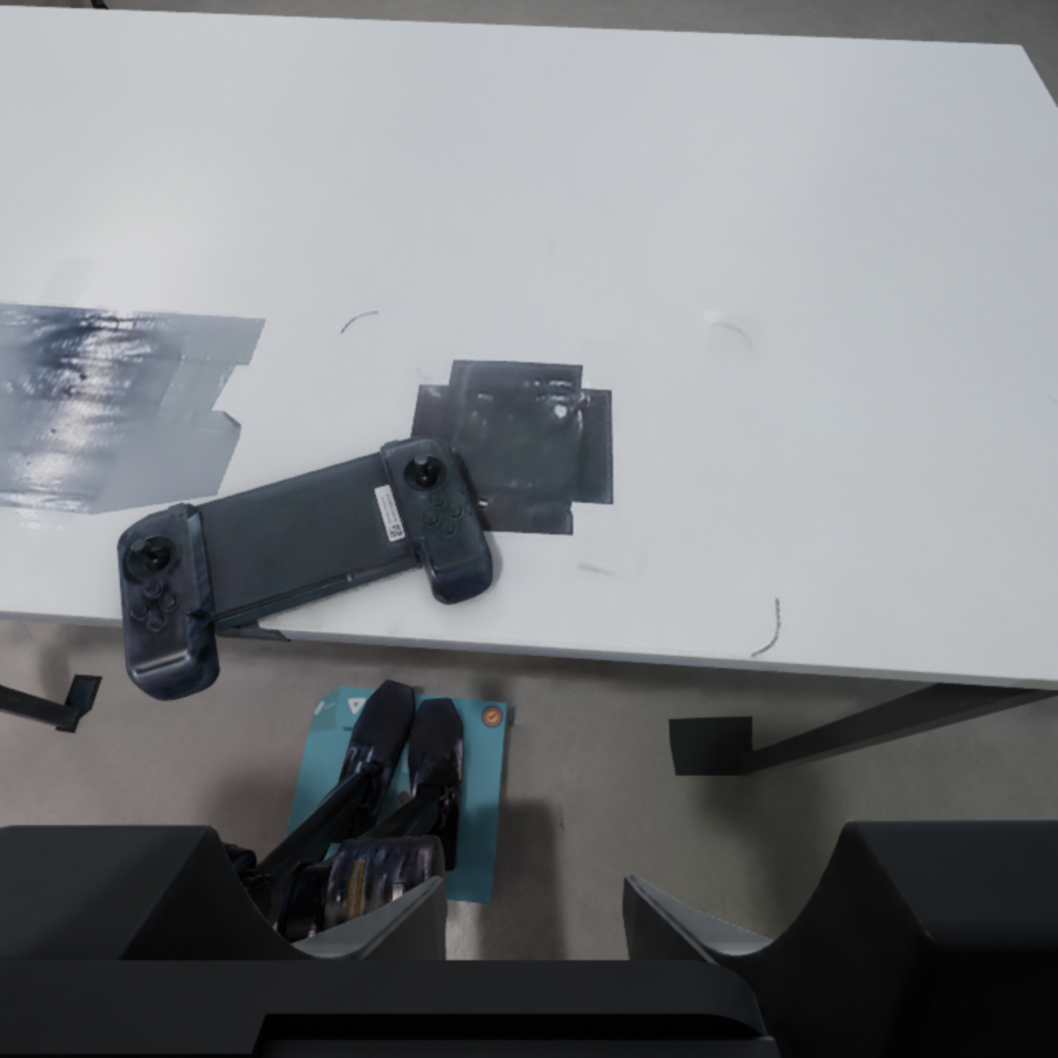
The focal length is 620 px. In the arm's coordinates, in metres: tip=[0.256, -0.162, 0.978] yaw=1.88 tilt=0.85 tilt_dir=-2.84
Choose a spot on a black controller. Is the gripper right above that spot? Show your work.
Black controller: at (294, 522)
Going straight down, the gripper lands at: (527, 859)
Error right in the picture ≈ -0.157 m
Error up in the picture ≈ 0.202 m
Picture right, in the arm's axes = (cos(yaw), sin(yaw)) = (cos(1.88), sin(1.88)) = (-0.304, 0.953)
Picture up, in the arm's axes = (-sin(yaw), cos(yaw)) = (-0.953, -0.304)
Move = error right × picture right + error up × picture up = -0.157 × (-0.304, 0.953) + 0.202 × (-0.953, -0.304) = (-0.145, -0.211) m
Target = tip + move = (0.256, -0.162) + (-0.145, -0.211) = (0.111, -0.373) m
Distance to move = √((-0.145)² + (-0.211)²) = 0.256 m
Lined up (within 0.02 m)? 0.256 ≥ 0.02, so no
